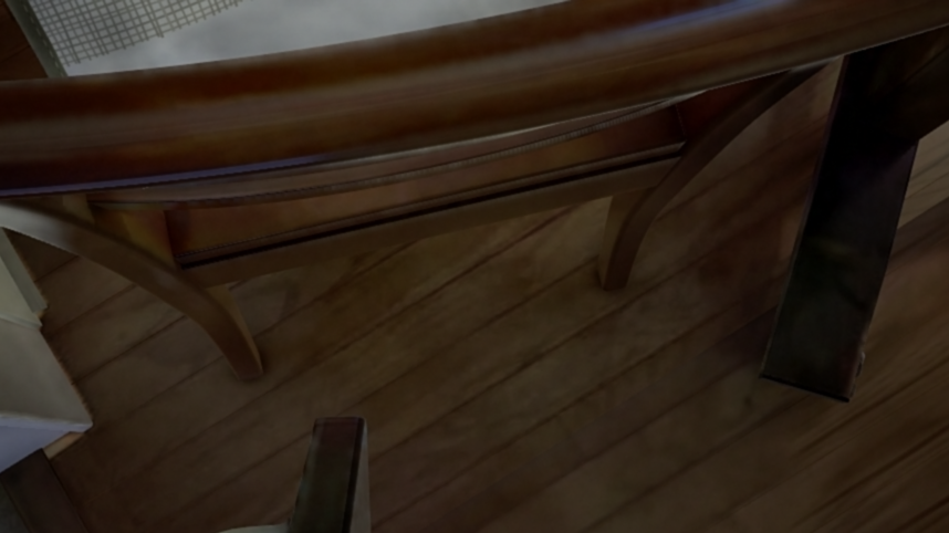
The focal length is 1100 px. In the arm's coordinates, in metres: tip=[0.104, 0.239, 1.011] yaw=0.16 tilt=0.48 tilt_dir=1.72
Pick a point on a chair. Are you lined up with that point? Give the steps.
Chair: at (54, 159)
Spot straight below the gripper: (459, 453)
Gap right in the picture: about -0.099 m
Gap up in the picture: about 0.048 m
Picture right, in the arm's axes = (cos(yaw), sin(yaw)) = (cos(0.16), sin(0.16)) = (0.987, 0.159)
Picture up, in the arm's axes = (-sin(yaw), cos(yaw)) = (-0.159, 0.987)
Move = gap right * picture right + gap up * picture up = -0.099 * (0.987, 0.159) + 0.048 * (-0.159, 0.987) = (-0.105, 0.032) m
New position = tip + move = (0.104, 0.239) + (-0.105, 0.032) = (-0.001, 0.271) m
Distance to move = sqrt((-0.105)^2 + 0.032^2) = 0.110 m
Lined up (within 0.02 m)? 0.110 >= 0.02, so no
